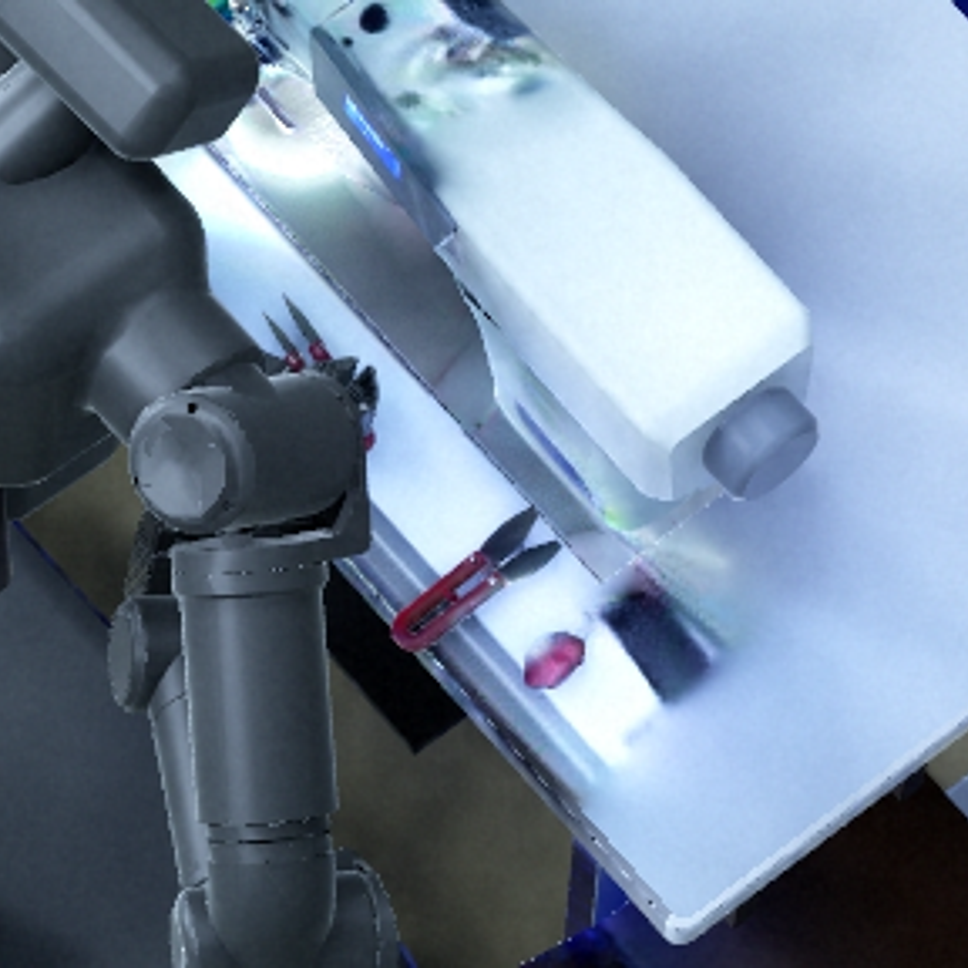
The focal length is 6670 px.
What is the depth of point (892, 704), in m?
4.45
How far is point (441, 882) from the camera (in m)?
5.24
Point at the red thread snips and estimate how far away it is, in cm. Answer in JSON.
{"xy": [458, 610], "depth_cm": 445.1}
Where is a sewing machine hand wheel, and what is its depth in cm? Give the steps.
Position in the image: (741, 448)
Opposite edges: (719, 485), (803, 401)
Span in the image = √((803 − 719)² + (485 − 401)²) = 119 px
Physical span ≈ 7.7 cm
Distance = focal length × physical span / span in the image = 6670 × 7.7 / 119 = 431.6 cm
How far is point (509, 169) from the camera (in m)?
4.33
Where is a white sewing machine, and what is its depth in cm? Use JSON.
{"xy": [542, 364], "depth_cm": 436.2}
